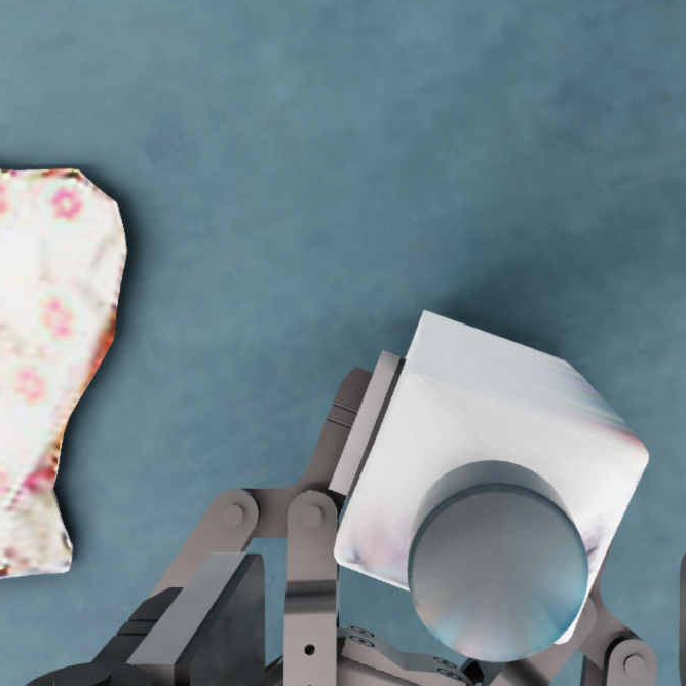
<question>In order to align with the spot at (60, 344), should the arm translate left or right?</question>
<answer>Left, judging by the image.</answer>
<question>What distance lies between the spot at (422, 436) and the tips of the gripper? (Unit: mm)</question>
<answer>The fingertips are 62 mm from the spot at (422, 436).</answer>
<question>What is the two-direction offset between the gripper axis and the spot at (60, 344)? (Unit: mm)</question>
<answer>In the tool frame, pointing the fingers straight at the spot at (60, 344) calls for a shift of 142 mm to the left and 19 mm up.</answer>
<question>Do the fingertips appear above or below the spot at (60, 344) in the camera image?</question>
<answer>The fingertips appear below the spot at (60, 344) in the camera image.</answer>
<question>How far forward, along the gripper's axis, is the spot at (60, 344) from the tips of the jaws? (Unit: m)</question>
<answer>That'd be 0.200 m.</answer>
